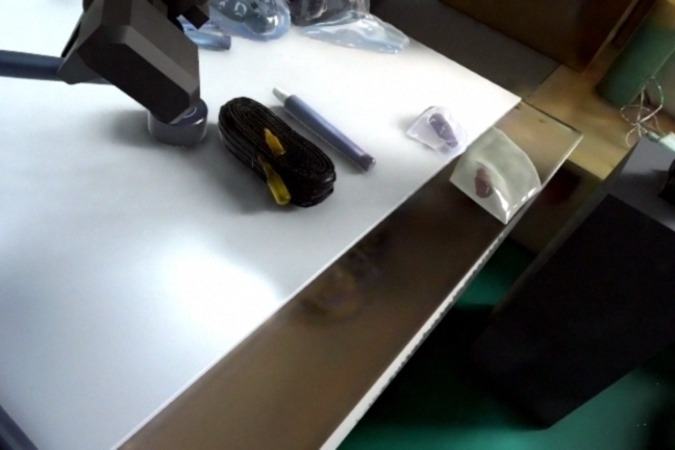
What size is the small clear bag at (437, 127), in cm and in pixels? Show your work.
Real span ~ 5.4 cm
Edges: (419, 115), (466, 147)
Apparent span = sqrt((466 - 419)**2 + (147 - 115)**2) = 57 px
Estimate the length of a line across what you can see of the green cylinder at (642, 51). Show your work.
Real span ~ 6.9 cm
Edges: (627, 40), (661, 65)
Apparent span = sqrt((661 - 627)**2 + (65 - 40)**2) = 42 px
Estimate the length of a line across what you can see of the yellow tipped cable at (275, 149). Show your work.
Real span ~ 4.8 cm
Edges: (253, 171), (296, 131)
Apparent span = sqrt((296 - 253)**2 + (171 - 131)**2) = 59 px
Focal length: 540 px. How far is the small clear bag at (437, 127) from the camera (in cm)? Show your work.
Depth = focal length * real span / apparent span = 540 * 5.4 / 57 = 51.2 cm
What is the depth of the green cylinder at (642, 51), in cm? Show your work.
Depth = focal length * real span / apparent span = 540 * 6.9 / 42 = 88.7 cm
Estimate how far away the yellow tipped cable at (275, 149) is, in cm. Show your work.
Depth = focal length * real span / apparent span = 540 * 4.8 / 59 = 43.9 cm
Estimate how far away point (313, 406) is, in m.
0.32
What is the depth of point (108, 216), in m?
0.38
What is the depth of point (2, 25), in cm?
51.5
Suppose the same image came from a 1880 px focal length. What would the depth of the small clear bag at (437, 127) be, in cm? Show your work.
Depth = focal length * real span / apparent span = 1880 * 5.4 / 57 = 178.1 cm
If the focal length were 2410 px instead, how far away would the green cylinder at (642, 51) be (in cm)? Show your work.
Depth = focal length * real span / apparent span = 2410 * 6.9 / 42 = 395.9 cm
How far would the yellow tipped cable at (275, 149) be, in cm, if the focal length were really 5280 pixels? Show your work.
Depth = focal length * real span / apparent span = 5280 * 4.8 / 59 = 429.6 cm
